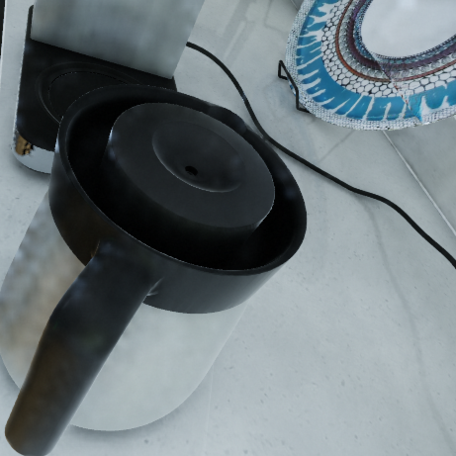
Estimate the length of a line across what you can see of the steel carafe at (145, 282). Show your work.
Actual size ~ 20.8 cm
Edge pixels: (92, 429), (210, 103)
Size in pixels = sqrt((210 - 92)**2 + (429 - 103)**2) = 347 px
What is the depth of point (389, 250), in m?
0.584
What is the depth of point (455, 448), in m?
0.418
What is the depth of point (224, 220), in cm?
20.5
